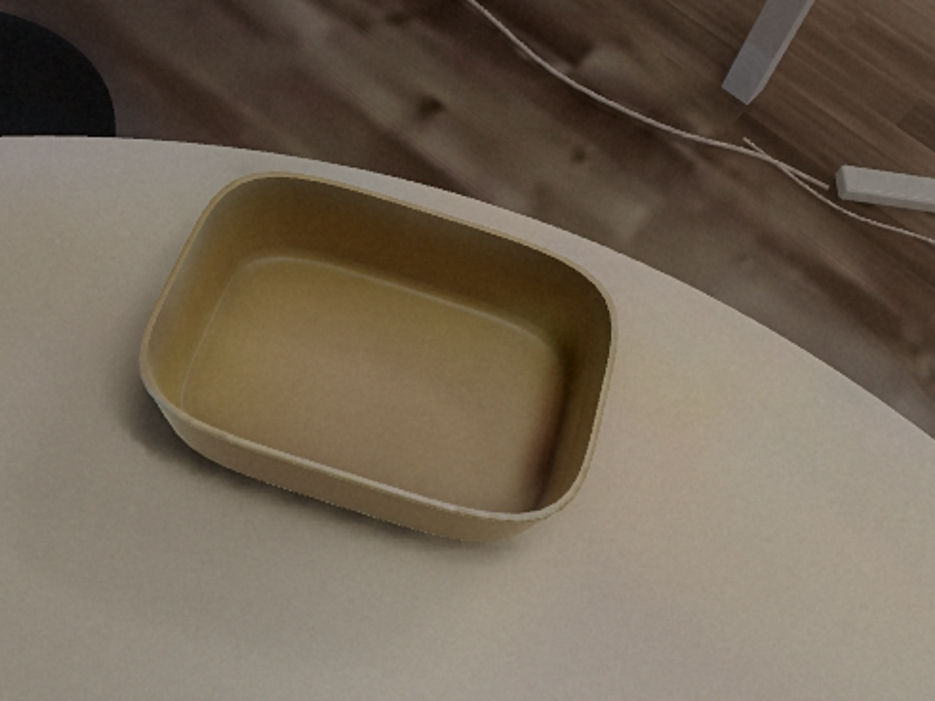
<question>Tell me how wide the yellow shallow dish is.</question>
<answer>Around 17.2 centimetres.</answer>
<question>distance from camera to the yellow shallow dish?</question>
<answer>Around 42.3 centimetres.</answer>
